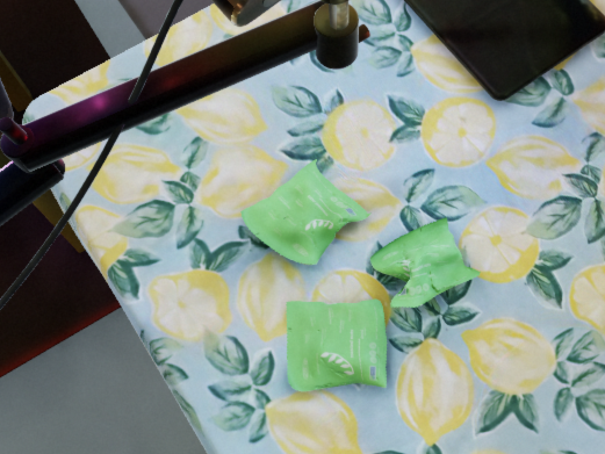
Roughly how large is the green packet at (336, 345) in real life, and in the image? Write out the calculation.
Physical span ~ 9.2 cm
Opposite edges: (287, 346), (386, 344)
Span in pixels = sqrt((386 - 287)**2 + (346 - 344)**2) = 99 px
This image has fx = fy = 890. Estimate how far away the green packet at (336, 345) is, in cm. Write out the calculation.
Distance = focal length * physical span / span in pixels = 890 * 9.2 / 99 = 82.7 cm
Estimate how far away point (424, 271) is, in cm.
80.4
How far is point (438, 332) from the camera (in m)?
0.82
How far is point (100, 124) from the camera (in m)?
0.56
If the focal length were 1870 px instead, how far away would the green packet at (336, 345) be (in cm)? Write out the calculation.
Distance = focal length * physical span / span in pixels = 1870 * 9.2 / 99 = 173.8 cm
